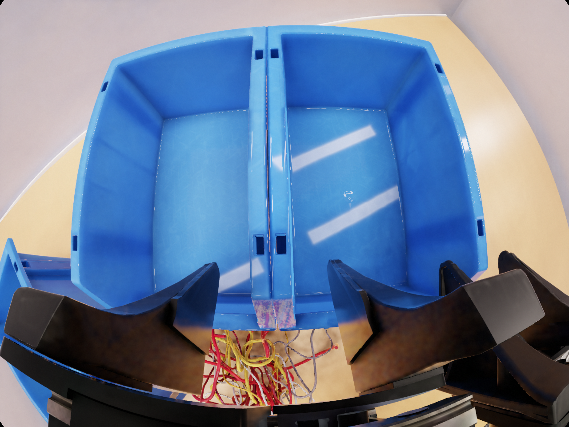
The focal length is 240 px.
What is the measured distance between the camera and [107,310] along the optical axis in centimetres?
6.0

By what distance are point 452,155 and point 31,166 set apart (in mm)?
558

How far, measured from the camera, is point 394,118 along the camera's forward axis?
0.24 m

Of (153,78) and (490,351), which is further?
(153,78)

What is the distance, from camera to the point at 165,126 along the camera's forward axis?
0.863ft

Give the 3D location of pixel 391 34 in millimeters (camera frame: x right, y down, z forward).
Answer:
(94, -157, 158)

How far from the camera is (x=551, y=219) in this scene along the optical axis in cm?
24.4

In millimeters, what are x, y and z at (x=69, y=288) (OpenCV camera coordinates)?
(-245, 86, 191)

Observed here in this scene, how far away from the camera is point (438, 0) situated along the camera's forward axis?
0.28 meters

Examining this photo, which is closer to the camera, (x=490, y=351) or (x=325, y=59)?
(x=490, y=351)

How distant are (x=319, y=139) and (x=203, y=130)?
134 mm

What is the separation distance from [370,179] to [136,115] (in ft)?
0.85

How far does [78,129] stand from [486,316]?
44.3 centimetres

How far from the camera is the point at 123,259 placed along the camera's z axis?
0.18 meters

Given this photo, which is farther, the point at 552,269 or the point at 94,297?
the point at 552,269

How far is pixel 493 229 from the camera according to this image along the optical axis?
0.24 meters

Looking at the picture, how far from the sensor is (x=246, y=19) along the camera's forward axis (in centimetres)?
24.8
